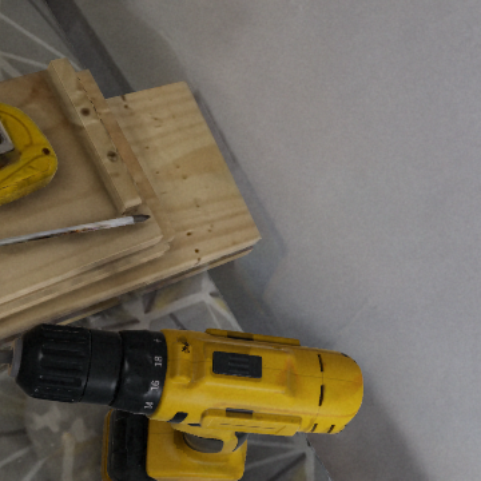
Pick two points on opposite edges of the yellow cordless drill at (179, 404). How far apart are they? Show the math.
True size ≈ 16.8 cm
Endpoints: (46, 400), (357, 410)
Size in the image = √((357 − 46)² + (410 − 400)²) = 311 px
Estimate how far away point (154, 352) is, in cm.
57.2
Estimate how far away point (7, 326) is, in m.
0.716
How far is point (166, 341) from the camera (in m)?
0.580
